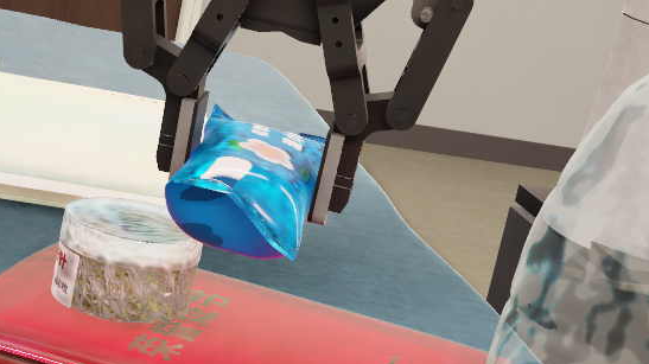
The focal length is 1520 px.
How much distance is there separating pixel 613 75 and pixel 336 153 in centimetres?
40.8

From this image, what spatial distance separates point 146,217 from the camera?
64.8cm

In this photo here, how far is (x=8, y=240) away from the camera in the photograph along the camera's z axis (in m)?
0.732

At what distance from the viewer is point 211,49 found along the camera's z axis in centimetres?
57.1

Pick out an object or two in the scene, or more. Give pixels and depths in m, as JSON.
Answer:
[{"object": "blue wet wipes pack", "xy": [236, 168], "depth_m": 0.546}]

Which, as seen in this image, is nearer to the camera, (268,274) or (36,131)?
(268,274)

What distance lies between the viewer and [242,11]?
0.562 meters

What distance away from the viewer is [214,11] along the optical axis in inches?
22.15

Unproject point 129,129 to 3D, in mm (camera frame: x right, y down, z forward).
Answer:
(-125, -34, 979)

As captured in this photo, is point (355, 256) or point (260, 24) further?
point (355, 256)

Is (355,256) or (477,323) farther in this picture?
(355,256)

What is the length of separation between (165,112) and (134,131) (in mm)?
398

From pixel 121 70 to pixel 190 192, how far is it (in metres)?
0.653

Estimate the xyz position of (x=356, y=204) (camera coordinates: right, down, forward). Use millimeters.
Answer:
(20, 14, 937)

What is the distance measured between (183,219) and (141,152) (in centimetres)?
38.0

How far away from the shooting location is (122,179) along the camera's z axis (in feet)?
2.757

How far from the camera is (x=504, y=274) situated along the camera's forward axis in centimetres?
102.0

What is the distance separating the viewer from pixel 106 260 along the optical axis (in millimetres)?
615
